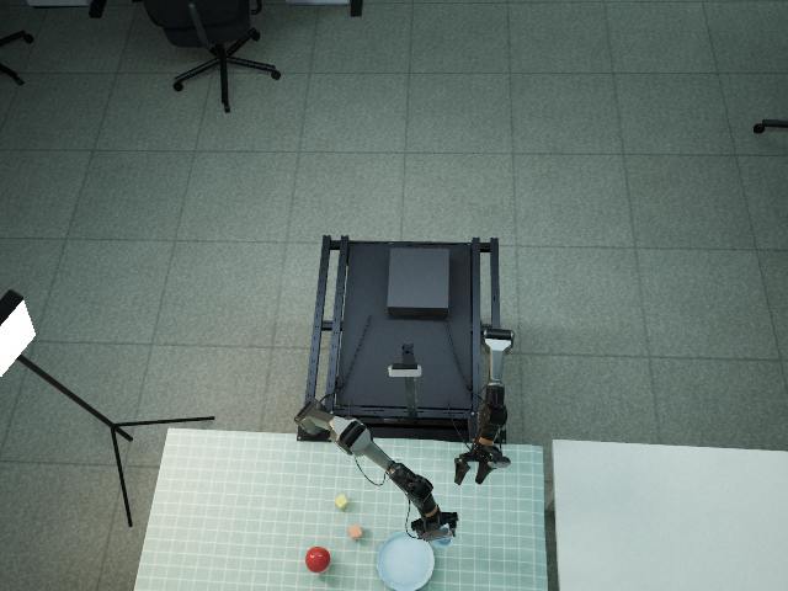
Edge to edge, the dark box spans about 0.23 m.
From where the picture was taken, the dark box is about 2.69 m away.
